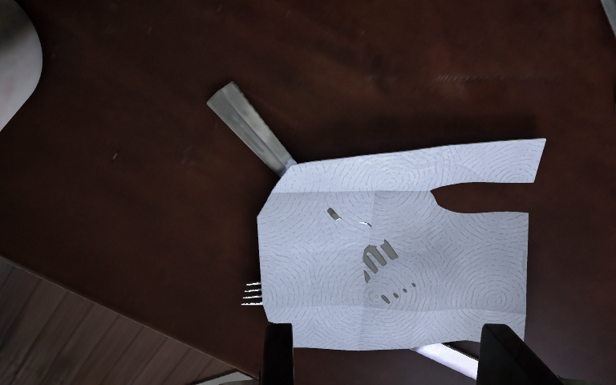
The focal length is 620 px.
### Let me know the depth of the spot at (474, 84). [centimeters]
33.1

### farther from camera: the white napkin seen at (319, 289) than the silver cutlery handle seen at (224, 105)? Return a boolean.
true

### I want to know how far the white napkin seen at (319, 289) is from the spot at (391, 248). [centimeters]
5.0

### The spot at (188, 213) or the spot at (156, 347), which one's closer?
spot at (188, 213)

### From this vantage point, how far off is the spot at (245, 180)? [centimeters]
34.8

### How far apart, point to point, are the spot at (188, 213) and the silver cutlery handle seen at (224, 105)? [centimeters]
7.0

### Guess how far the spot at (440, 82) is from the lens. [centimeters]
33.0

